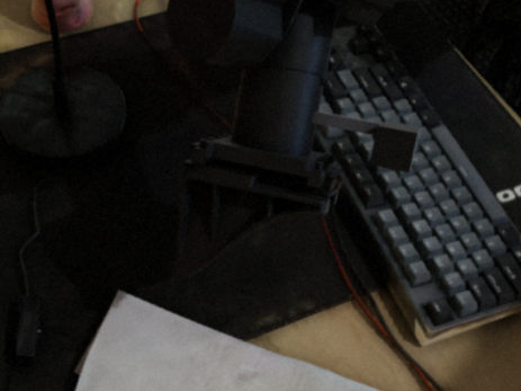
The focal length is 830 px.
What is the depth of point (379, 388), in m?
0.675
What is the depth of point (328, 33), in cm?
55.5
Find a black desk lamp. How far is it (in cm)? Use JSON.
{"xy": [51, 97], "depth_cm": 81.4}
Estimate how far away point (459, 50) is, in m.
1.081
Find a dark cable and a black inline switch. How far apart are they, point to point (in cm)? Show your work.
Dark cable: pixel (335, 228), depth ≈ 75.9 cm
Black inline switch: pixel (21, 354), depth ≈ 64.4 cm
Difference in the image plane ≈ 27.3 cm
Depth difference = 75.9 - 64.4 = 11.5 cm
Distance = √(difference in the image plane² + depth difference²) = √(27.3² + 11.5²) = 29.6 cm
